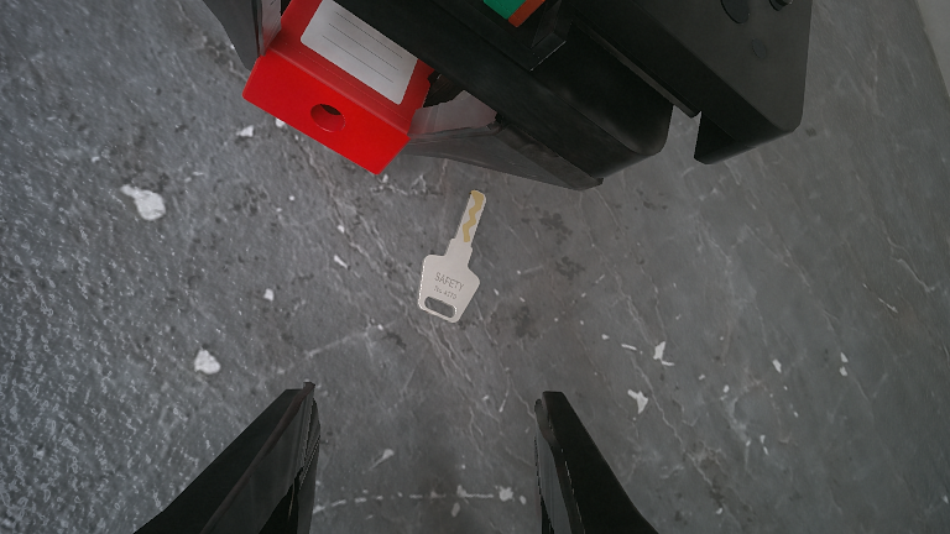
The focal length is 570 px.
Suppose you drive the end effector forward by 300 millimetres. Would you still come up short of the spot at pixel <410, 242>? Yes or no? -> No
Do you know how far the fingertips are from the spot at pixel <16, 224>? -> About 136 millimetres
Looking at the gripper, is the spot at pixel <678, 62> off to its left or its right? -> Right
